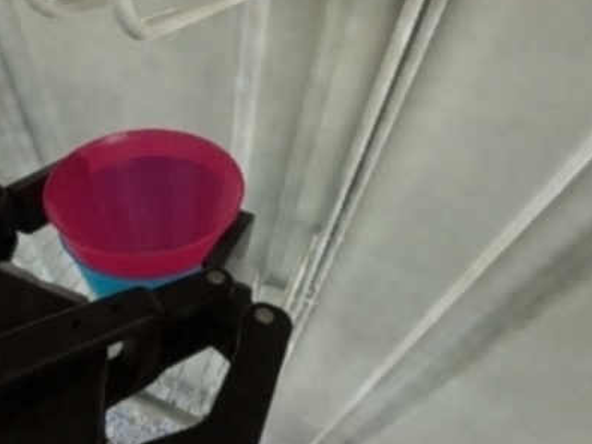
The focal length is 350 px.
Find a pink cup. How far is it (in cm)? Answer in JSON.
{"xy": [144, 218], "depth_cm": 19.6}
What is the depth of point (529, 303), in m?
0.20
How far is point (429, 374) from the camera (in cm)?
27.8
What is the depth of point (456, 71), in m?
0.13
